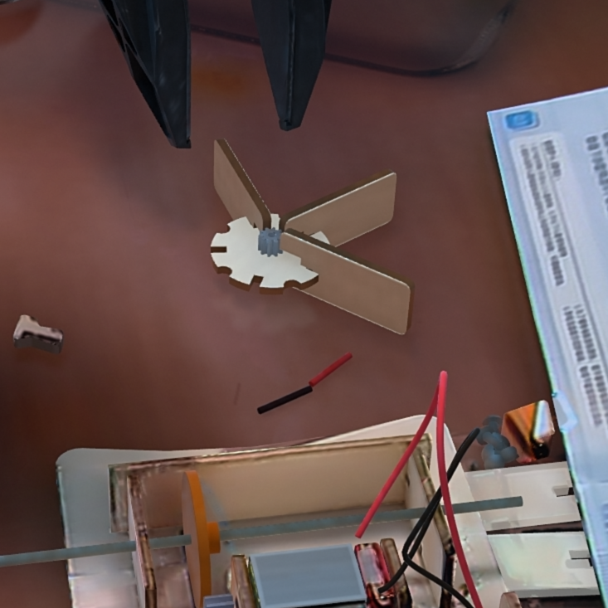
Question: I'd like to know the distance between the small scrap seen at (34, 338) and the partly assembled paddle wheel seen at (250, 255). Give it in cm.
Answer: 5.5

Question: At what distance from the camera does the partly assembled paddle wheel seen at (250, 255) appear? Give it in cm.
Answer: 42.0

Question: camera to the spot at pixel (561, 337) distance pls
Give it in cm.
Answer: 40.2

Question: Work out how far the spot at pixel (64, 461) is from the camera's viewpoint. Give it in cm.
Answer: 36.9

Question: Which sits in front relative to the camera, the orange small block seen at (518, 425) or the spot at pixel (576, 211)?
Answer: orange small block seen at (518, 425)

Question: Quick check: how far is the orange small block seen at (518, 425) from the spot at pixel (64, 461)? Give it in cm.
Answer: 9.5

